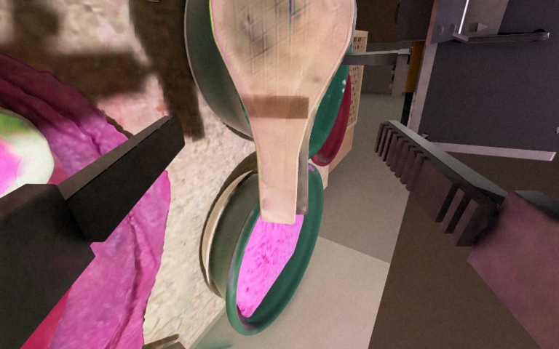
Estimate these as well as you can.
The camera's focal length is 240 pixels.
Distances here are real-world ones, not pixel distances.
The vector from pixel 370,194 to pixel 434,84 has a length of 98.0 centimeters.
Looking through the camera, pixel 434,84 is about 14.2 centimeters away.
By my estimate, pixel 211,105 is 38.7 centimeters from the camera.
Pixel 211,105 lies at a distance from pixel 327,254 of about 59.1 centimeters.
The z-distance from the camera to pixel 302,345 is 53.0 centimeters.
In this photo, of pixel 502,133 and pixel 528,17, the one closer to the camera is pixel 528,17.
